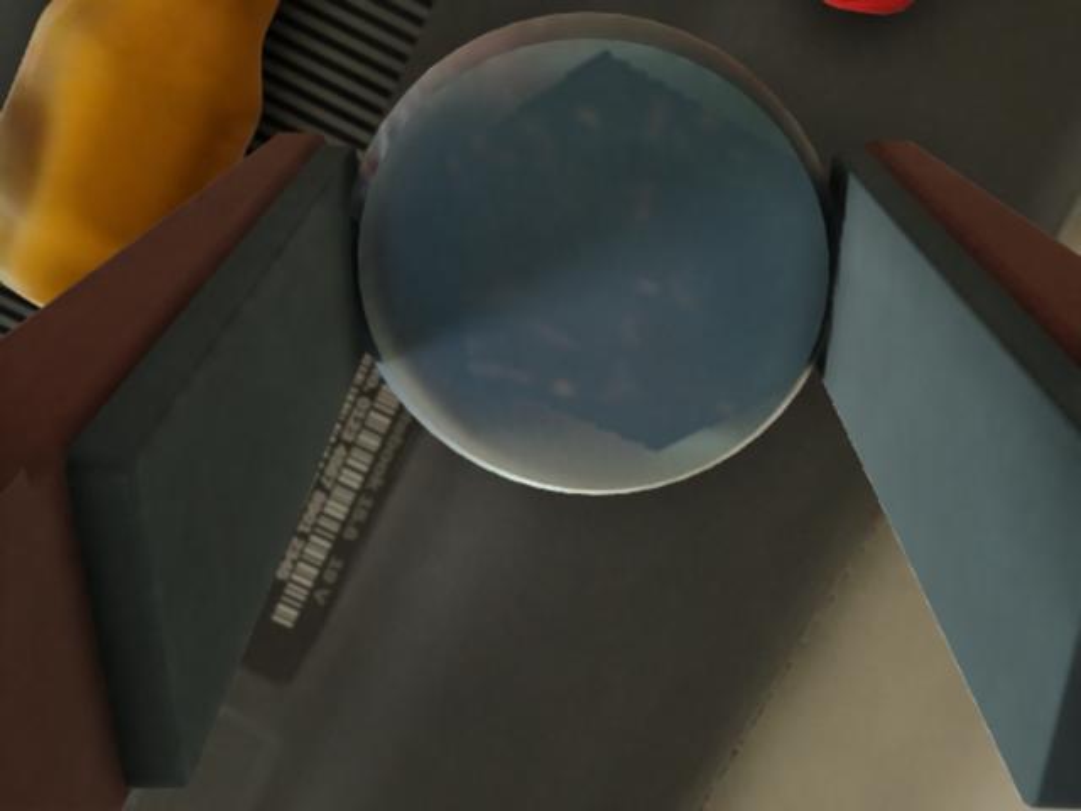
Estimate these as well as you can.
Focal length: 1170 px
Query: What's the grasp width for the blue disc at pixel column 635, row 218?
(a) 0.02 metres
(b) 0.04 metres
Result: b
